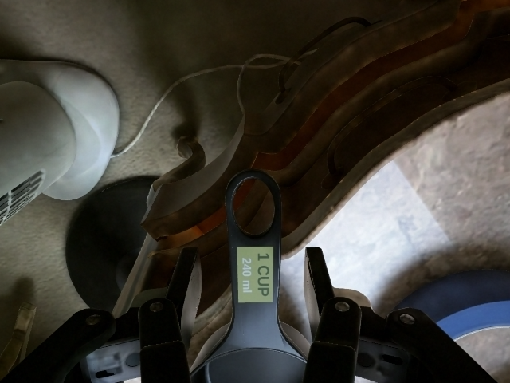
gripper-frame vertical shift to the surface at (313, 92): Up 5cm
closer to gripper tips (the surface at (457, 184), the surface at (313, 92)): The surface at (457, 184)
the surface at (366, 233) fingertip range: 6cm
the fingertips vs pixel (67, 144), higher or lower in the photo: Lower
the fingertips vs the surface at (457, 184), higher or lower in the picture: Lower
